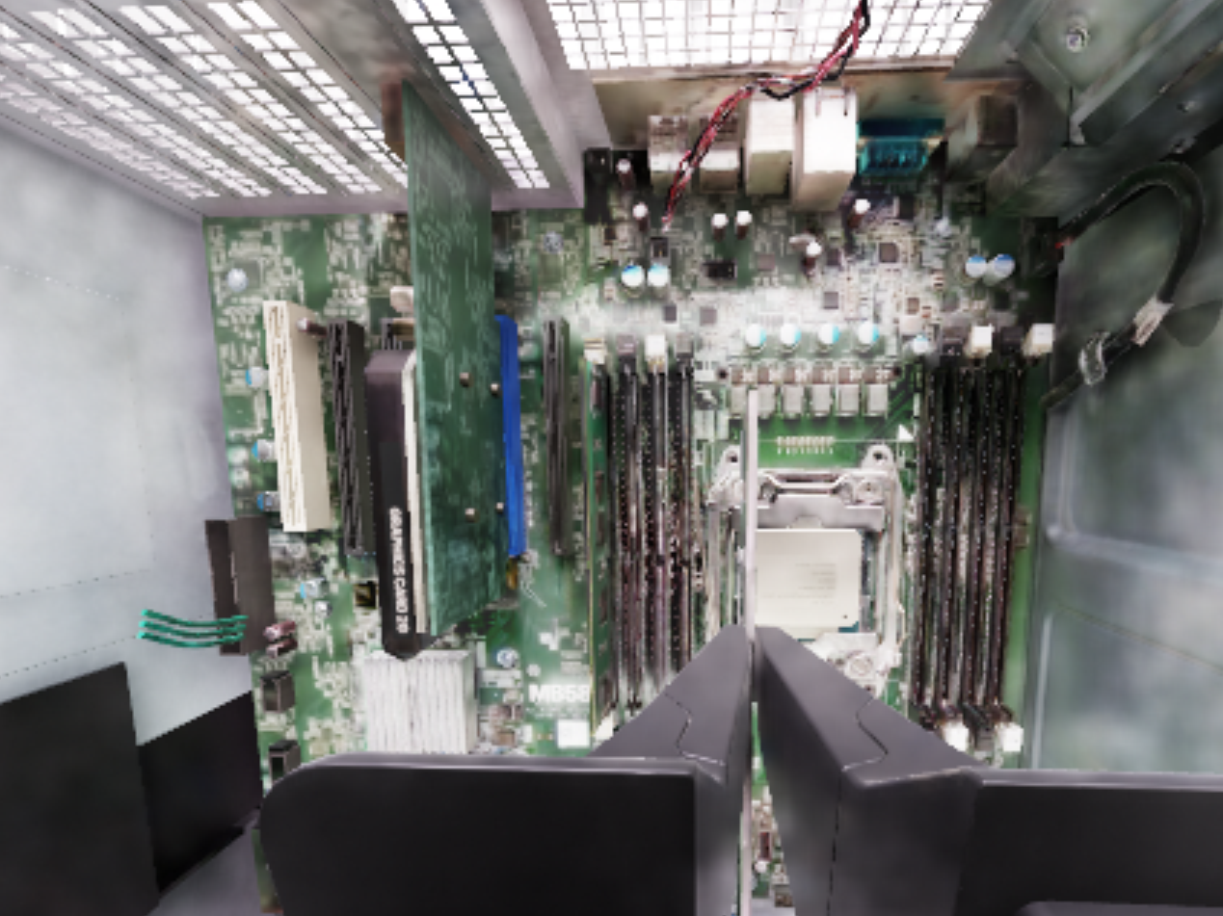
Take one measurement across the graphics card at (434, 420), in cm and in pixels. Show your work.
Physical size ~ 14.8 cm
Endpoints: (420, 96), (444, 638)
Apparent size = sqrt((444 - 420)**2 + (638 - 96)**2) = 543 px
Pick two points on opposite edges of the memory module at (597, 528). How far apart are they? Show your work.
Physical size ~ 13.3 cm
Endpoints: (592, 361), (603, 718)
Apparent size = sqrt((603 - 592)**2 + (718 - 361)**2) = 357 px
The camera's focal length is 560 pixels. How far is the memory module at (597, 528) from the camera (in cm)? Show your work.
Depth = focal length * physical size / apparent size = 560 * 13.3 / 357 = 20.9 cm
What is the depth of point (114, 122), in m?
0.16
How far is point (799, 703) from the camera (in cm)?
7.1
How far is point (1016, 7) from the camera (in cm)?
14.7
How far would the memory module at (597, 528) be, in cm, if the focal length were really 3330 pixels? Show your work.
Depth = focal length * physical size / apparent size = 3330 * 13.3 / 357 = 124.1 cm
